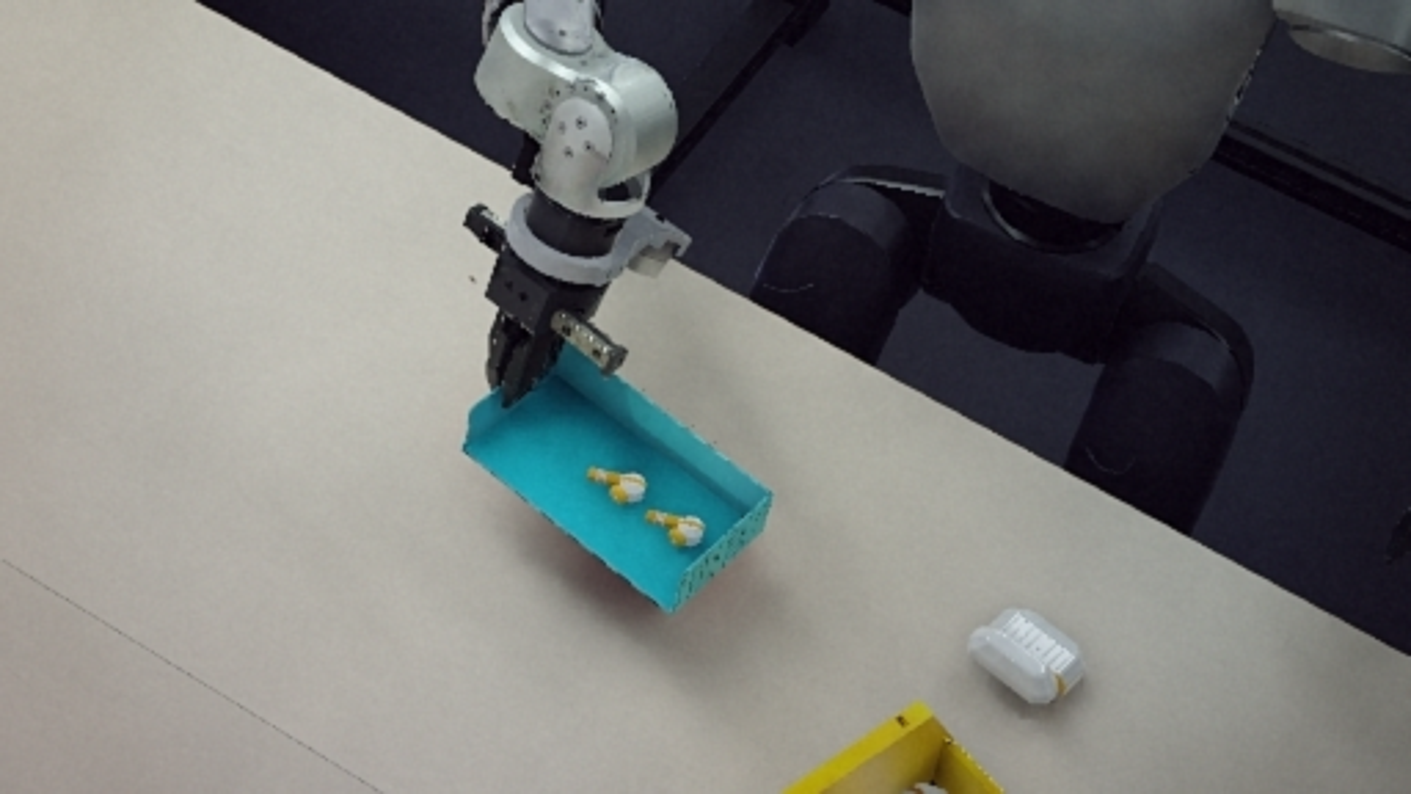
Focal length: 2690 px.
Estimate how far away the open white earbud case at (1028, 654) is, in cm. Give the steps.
Physical size ≈ 5.5 cm
Edge pixels: (989, 623), (1071, 688)
Apparent size = sqrt((1071 - 989)^2 + (688 - 623)^2) = 105 px
Depth = focal length * physical size / apparent size = 2690 * 5.5 / 105 = 140.9 cm
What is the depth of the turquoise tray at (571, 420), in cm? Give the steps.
Physical size ≈ 8.1 cm
Edge pixels: (567, 531), (662, 411)
Apparent size = sqrt((662 - 567)^2 + (531 - 411)^2) = 153 px
Depth = focal length * physical size / apparent size = 2690 * 8.1 / 153 = 142.4 cm
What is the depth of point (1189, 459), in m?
1.715
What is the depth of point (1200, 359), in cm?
171.1
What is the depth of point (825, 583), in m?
1.470
